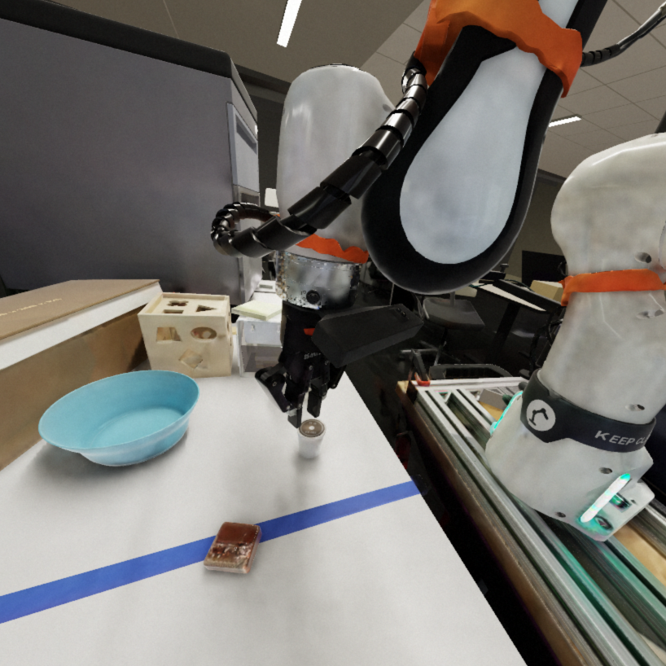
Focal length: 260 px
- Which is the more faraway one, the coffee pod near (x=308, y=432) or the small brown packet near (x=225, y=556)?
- the coffee pod
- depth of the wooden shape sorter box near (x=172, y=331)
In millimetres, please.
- 676 mm
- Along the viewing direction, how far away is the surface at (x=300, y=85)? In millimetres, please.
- 212 mm
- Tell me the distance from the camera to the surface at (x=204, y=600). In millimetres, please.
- 246 mm
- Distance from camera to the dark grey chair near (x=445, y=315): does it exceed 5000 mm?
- no
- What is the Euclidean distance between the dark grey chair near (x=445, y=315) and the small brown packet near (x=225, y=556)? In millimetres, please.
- 2087 mm
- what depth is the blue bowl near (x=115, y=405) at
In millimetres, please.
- 462 mm
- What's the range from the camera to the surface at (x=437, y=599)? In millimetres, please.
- 240 mm
